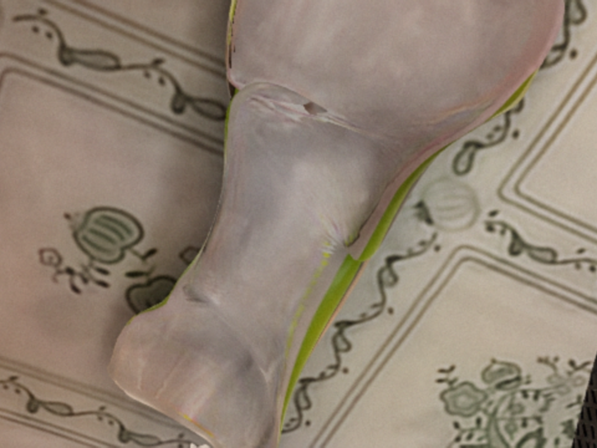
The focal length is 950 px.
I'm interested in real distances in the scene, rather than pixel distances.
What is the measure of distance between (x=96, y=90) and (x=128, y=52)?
0.010 meters

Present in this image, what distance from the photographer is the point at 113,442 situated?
229mm

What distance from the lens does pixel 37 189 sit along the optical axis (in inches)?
7.41

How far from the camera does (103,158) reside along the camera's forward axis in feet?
0.609

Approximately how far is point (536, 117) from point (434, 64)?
36 millimetres

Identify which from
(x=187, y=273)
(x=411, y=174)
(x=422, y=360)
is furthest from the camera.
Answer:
(x=422, y=360)

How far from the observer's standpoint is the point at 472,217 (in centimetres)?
19.7

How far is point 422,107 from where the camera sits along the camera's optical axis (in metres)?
0.155

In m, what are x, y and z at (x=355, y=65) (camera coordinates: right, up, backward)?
(0.009, 0.027, -0.160)

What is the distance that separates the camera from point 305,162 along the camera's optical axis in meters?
0.165

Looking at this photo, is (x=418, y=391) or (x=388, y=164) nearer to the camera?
(x=388, y=164)

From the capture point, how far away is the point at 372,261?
20.2 cm

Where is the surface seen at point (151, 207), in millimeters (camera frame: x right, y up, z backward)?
(-30, 3, -192)

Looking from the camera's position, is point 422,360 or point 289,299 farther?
point 422,360

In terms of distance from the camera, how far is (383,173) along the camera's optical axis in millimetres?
161

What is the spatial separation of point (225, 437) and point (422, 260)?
0.056 m

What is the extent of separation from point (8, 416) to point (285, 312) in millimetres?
87
